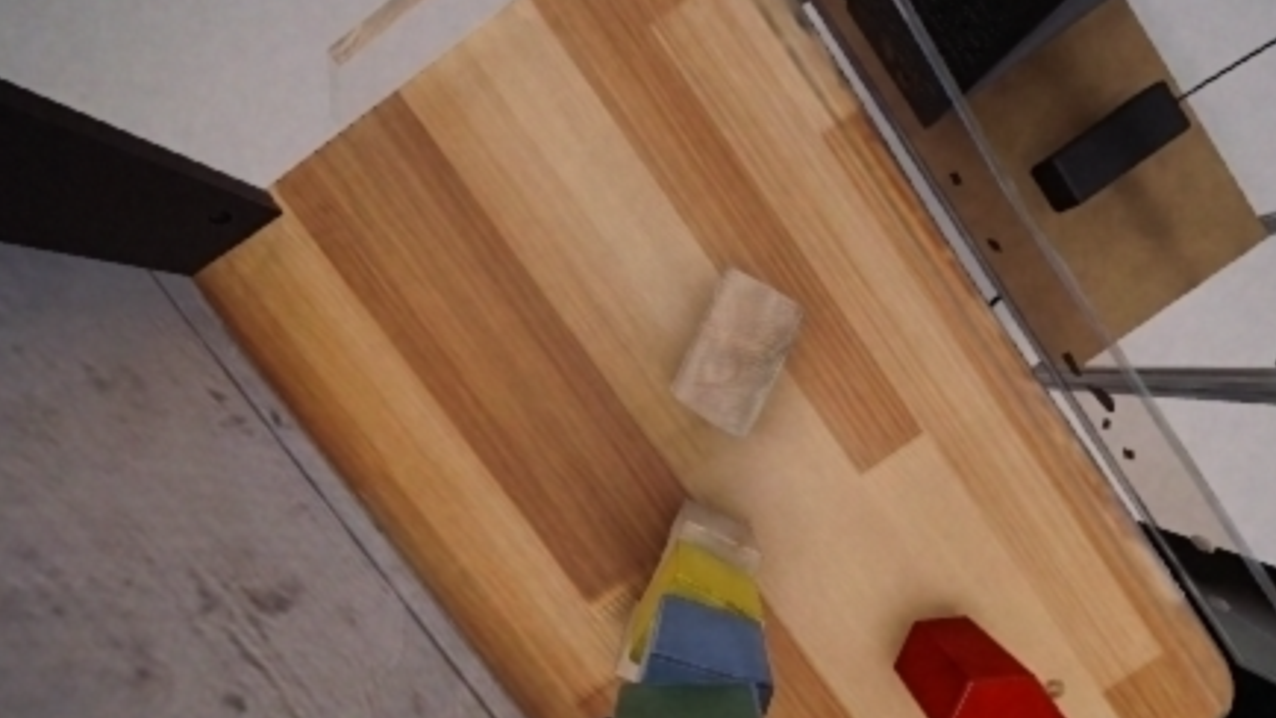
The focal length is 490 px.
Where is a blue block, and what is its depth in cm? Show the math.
Pixel: (724, 640)
Edge pixels: (647, 636), (769, 670)
Size in the image = sqrt((769 - 647)^2 + (670 - 636)^2) = 127 px
Actual size ≈ 2.9 cm
Depth = focal length * actual size / size in the image = 490 * 2.9 / 127 = 11.2 cm
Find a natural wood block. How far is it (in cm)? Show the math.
Pixel: (721, 360)
Edge pixels: (705, 419), (768, 285)
Size in the image = sqrt((768 - 705)^2 + (419 - 285)^2) = 148 px
Actual size ≈ 4.8 cm
Depth = focal length * actual size / size in the image = 490 * 4.8 / 148 = 15.9 cm
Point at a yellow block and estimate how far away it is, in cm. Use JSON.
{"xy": [680, 581], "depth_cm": 13.5}
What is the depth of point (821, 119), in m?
0.184
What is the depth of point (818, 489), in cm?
19.4
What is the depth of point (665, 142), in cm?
18.4
